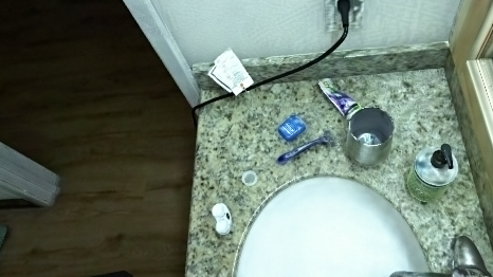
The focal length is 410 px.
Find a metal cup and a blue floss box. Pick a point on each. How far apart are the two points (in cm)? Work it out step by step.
Metal cup: at (370, 119), depth ≈ 80.0 cm
Blue floss box: at (286, 130), depth ≈ 85.7 cm
Gap across the image ≈ 16.5 cm
Depth gap = 85.7 − 80.0 = 5.7 cm
Total distance = √(gap across the image² + depth gap²) = √(16.5² + 5.7²) = 17.5 cm
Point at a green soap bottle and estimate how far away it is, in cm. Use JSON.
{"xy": [423, 185], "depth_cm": 69.0}
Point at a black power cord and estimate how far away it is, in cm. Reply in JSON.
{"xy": [345, 10], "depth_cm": 71.3}
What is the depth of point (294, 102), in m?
0.91
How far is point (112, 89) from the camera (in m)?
2.09
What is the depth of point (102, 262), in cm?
166.6
